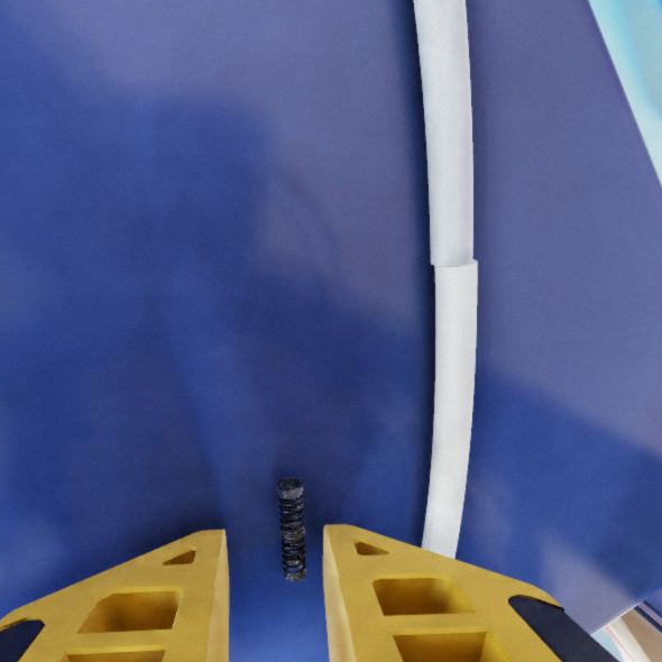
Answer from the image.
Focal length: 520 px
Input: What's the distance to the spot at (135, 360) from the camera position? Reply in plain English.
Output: About 7.7 cm.
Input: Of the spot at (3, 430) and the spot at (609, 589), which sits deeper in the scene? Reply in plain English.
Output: The spot at (609, 589) lies farther out.
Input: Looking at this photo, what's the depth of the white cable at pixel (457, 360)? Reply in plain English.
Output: It's about 8.7 cm away.
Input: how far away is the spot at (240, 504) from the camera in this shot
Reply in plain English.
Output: Maybe 8.8 cm.
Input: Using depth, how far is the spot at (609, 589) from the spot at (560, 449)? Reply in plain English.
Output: Somewhere around 4.4 cm.
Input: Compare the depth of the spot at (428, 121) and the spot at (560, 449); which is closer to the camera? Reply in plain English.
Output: That's the spot at (428, 121).
